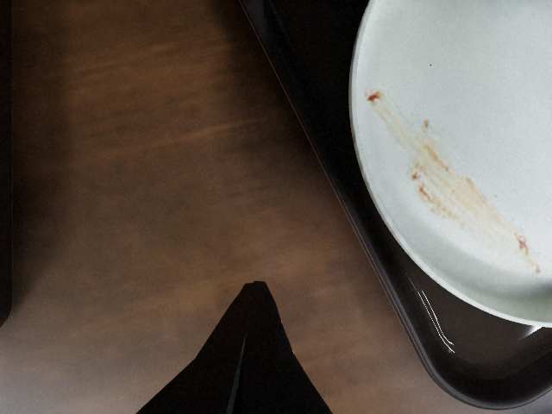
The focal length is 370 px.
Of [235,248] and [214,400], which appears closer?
[214,400]

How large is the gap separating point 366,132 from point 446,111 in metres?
0.040

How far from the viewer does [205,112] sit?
7.32 inches

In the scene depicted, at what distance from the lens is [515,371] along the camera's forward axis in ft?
0.643

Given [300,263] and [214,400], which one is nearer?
[214,400]

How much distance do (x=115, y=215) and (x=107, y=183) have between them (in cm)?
1.6

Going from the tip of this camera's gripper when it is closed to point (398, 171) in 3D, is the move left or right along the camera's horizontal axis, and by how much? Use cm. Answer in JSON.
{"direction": "right", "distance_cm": 6.0}

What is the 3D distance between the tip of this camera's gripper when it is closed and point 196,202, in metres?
0.099

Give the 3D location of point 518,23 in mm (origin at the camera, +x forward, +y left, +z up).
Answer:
(178, -116, 88)

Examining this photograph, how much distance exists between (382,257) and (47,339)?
16.4cm

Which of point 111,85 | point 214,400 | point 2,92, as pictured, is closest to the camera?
point 214,400

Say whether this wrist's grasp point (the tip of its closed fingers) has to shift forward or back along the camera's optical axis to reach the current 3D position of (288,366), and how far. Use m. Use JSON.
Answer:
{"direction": "back", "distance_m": 0.040}

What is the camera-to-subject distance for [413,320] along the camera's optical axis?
0.598 ft

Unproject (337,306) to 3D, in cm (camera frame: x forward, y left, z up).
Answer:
(19.3, -3.2, -5.2)

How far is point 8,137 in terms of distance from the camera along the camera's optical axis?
0.166 meters

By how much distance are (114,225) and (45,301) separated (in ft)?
0.155

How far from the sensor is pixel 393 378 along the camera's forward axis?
0.196m

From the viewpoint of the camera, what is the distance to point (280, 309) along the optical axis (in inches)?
7.45

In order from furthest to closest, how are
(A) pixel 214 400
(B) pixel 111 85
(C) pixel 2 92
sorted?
(B) pixel 111 85 > (C) pixel 2 92 > (A) pixel 214 400

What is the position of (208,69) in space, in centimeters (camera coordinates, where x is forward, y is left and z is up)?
(18.7, 3.4, 6.9)

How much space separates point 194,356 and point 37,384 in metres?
0.073

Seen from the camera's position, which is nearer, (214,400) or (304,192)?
(214,400)

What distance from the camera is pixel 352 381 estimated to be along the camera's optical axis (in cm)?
19.3

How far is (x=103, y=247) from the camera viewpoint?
17.9 cm

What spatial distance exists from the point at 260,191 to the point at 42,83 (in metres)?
0.116

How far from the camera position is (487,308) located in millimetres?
148

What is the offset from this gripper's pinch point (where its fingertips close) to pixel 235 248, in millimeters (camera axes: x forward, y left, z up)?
(90, 15, 5)
